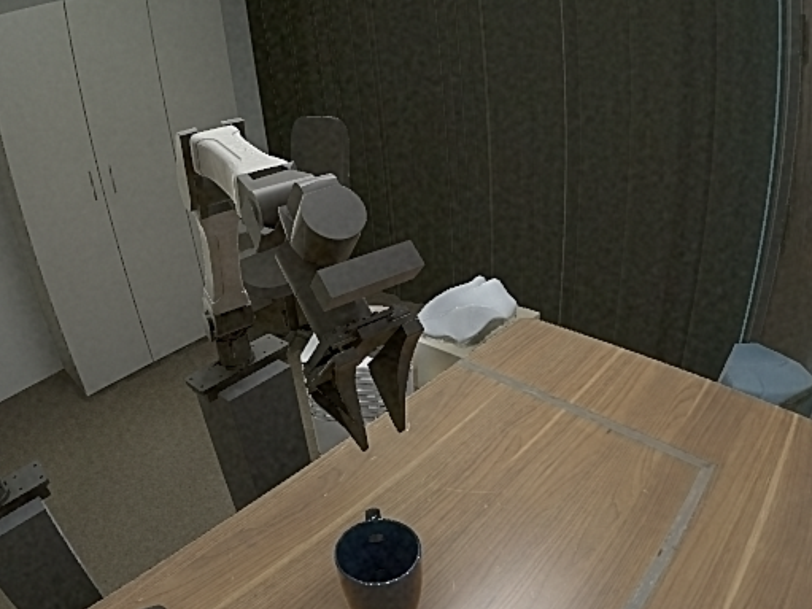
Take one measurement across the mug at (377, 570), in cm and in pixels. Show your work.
Real span ≈ 8.0 cm
Edge pixels: (336, 570), (422, 570)
Span in pixels = 422 − 336 = 86 px
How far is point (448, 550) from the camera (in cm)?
62.4
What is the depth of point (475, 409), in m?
0.85
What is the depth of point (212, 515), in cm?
189.0
